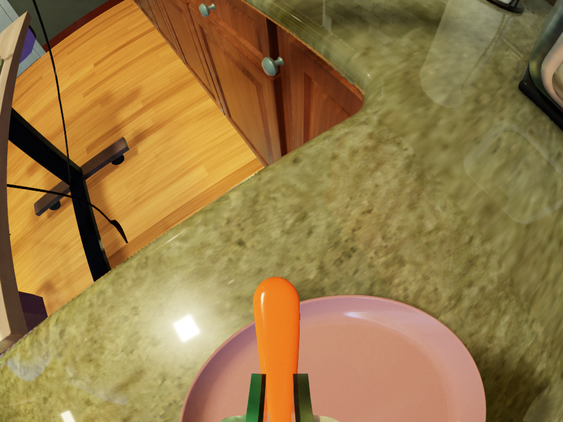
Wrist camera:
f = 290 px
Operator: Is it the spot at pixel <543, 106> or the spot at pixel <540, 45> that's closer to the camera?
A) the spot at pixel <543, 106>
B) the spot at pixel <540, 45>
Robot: B
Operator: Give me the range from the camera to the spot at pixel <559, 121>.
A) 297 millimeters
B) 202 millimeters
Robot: B
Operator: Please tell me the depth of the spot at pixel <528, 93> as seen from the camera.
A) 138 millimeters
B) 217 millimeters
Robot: B
